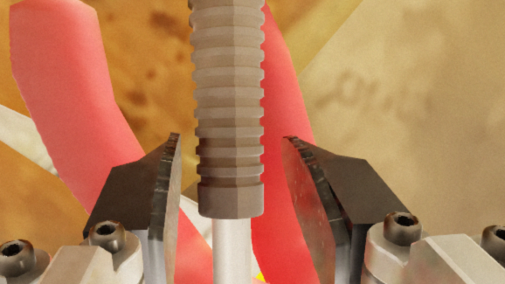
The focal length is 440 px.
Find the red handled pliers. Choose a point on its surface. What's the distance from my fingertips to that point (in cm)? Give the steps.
Where the fingertips would meet: pixel (230, 146), depth ≈ 13.4 cm
Red handled pliers: pixel (93, 138), depth ≈ 13.1 cm
Forward = object depth - fingertip depth = 13.1 - 13.4 = -0.3 cm
Right of the fingertips ≈ -4.1 cm
Down from the fingertips ≈ -0.3 cm
Total distance = √(forward² + right² + down²) = √((-0.3)² + (-4.1)² + (-0.3)²) = 4.1 cm
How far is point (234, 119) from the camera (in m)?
0.124
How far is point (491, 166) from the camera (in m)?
0.164
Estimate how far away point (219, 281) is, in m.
0.129
